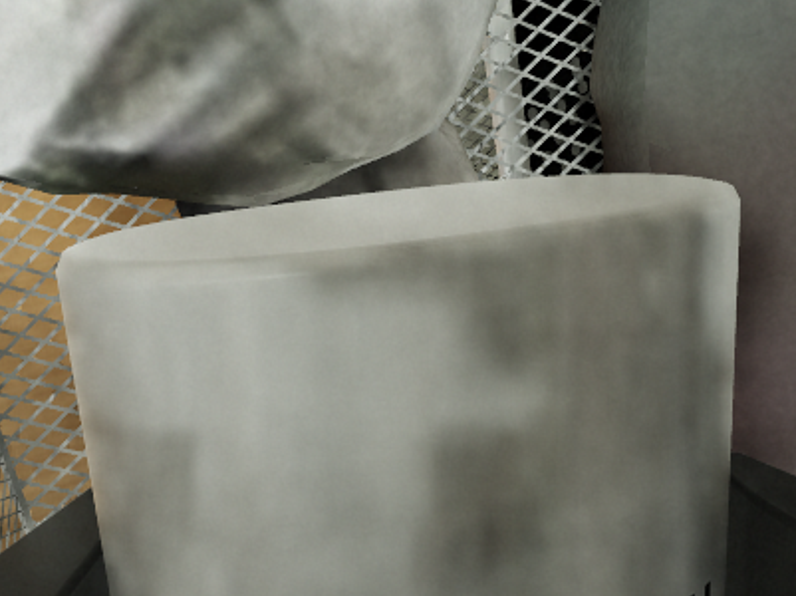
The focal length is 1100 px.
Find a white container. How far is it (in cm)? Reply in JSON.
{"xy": [511, 432], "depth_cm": 7.9}
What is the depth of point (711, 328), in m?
0.09
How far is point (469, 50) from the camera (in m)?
0.21
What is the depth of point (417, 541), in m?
0.08
